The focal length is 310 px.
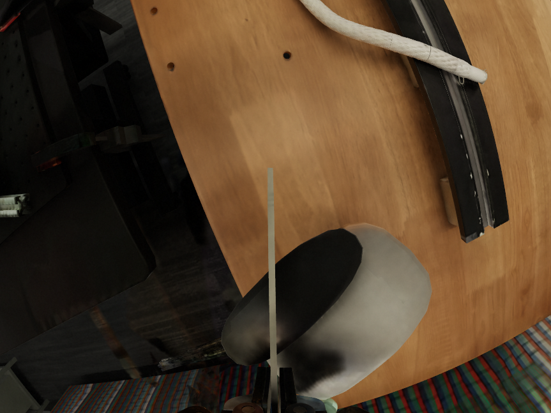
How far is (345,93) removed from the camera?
0.32 metres

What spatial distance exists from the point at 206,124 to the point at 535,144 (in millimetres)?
443

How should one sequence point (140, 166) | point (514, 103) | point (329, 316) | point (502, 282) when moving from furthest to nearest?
point (140, 166)
point (502, 282)
point (514, 103)
point (329, 316)

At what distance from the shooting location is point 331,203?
1.137 ft

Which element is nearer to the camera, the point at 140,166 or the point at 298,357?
the point at 298,357

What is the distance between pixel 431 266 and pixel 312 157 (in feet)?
0.70

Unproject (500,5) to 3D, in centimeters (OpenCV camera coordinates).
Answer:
(30.5, -28.1, 27.4)

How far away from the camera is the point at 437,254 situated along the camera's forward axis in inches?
14.08

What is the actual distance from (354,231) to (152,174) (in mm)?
917

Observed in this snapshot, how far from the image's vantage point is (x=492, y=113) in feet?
1.02

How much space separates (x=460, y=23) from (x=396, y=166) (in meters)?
0.21

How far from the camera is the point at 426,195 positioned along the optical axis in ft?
1.12

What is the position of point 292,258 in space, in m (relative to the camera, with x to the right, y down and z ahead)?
(0.009, 0.027, 0.157)

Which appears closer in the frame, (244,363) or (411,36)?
(244,363)

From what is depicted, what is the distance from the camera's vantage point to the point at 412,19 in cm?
24.3

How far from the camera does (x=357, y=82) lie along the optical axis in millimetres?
314

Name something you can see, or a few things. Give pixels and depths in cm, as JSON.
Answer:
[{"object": "white rope", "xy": [380, 37], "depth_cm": 24.1}, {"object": "long black slab", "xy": [474, 160], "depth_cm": 28.2}]

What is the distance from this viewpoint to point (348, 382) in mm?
155
